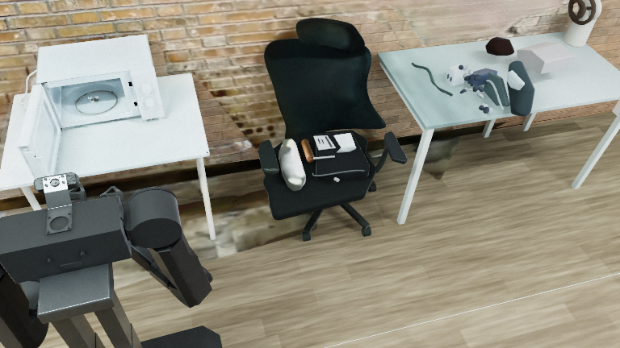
Measured in 3D, the distance from the turntable plate at (x=77, y=102) to the white card at (x=320, y=140) is 3.7 ft.
From the lens, the pale leaflet at (x=347, y=147) is about 7.9 ft away.
The picture puts the turntable plate at (x=77, y=102) at a depth of 6.9 ft.
The black bag at (x=335, y=167) appears at a camera distance of 7.6 ft.
Checking the spot at pixel (x=371, y=154) against the white card at (x=320, y=140), the farther from the camera turns out to be the spot at pixel (x=371, y=154).
The estimated distance from the spot at pixel (x=364, y=157) to the spot at pixel (x=232, y=310) is 3.3 ft.
The depth of the spot at pixel (x=481, y=271) is 8.4 ft.
